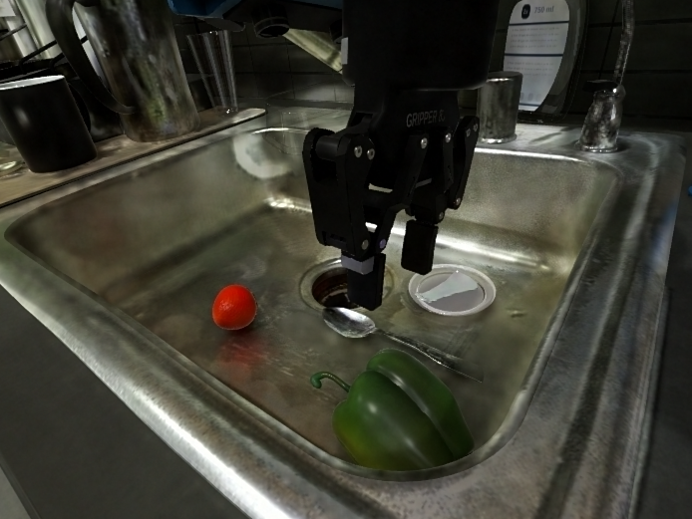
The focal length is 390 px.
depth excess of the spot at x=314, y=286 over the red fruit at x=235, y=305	108 mm
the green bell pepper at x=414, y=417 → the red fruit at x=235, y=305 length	222 mm
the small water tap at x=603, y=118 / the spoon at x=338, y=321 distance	315 mm
